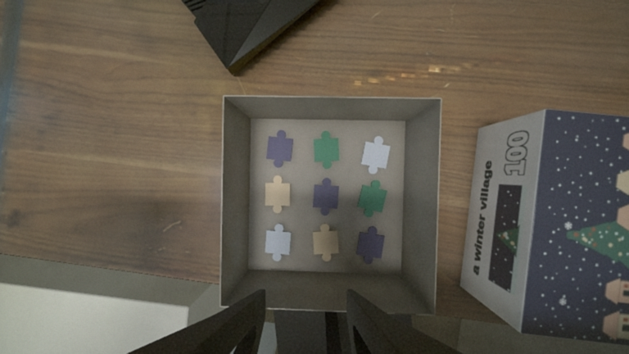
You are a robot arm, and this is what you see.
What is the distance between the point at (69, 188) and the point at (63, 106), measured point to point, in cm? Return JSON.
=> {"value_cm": 8}
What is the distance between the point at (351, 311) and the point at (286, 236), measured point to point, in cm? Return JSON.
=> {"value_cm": 11}
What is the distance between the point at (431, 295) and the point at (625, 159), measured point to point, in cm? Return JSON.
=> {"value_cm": 16}
